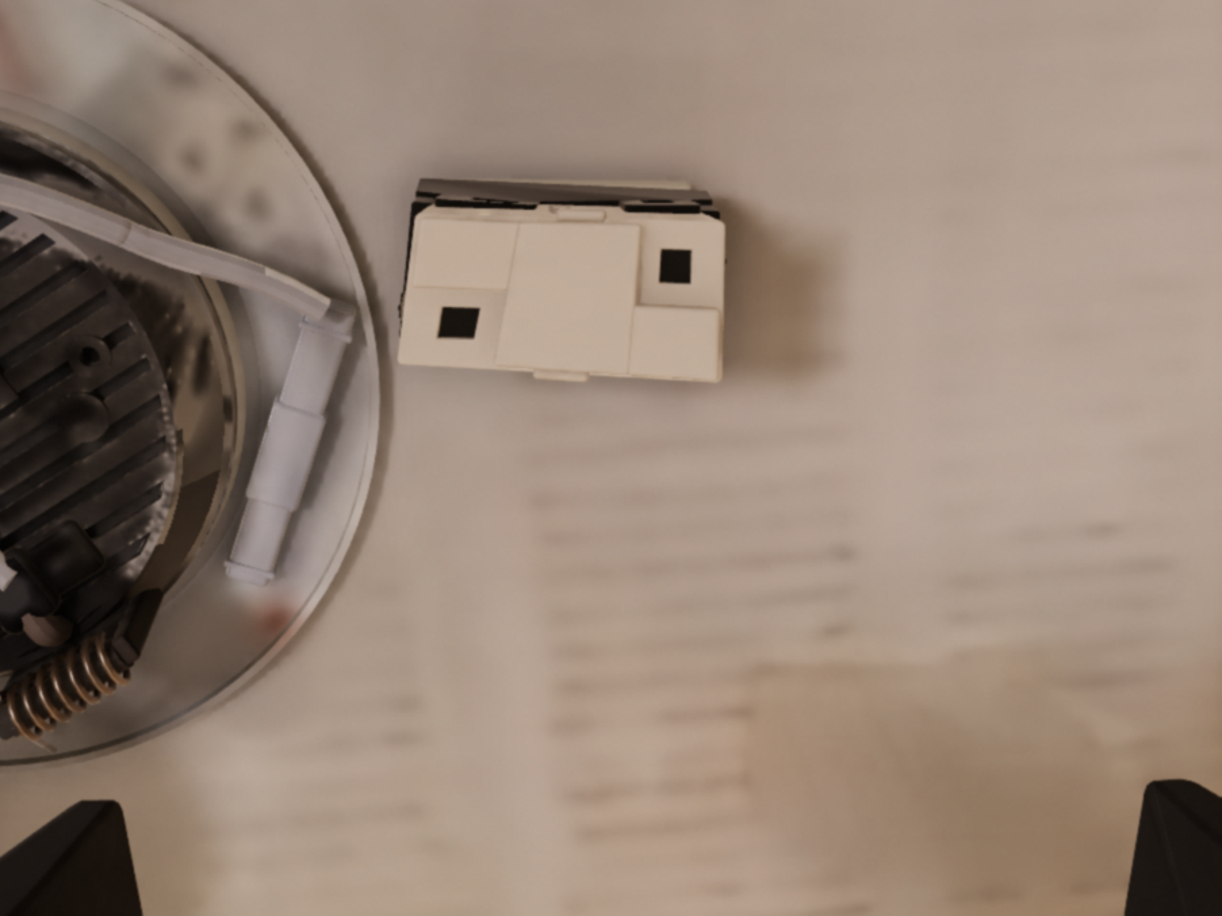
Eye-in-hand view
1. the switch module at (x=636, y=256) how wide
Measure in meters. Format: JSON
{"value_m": 0.038}
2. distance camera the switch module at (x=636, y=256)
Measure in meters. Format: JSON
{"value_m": 0.189}
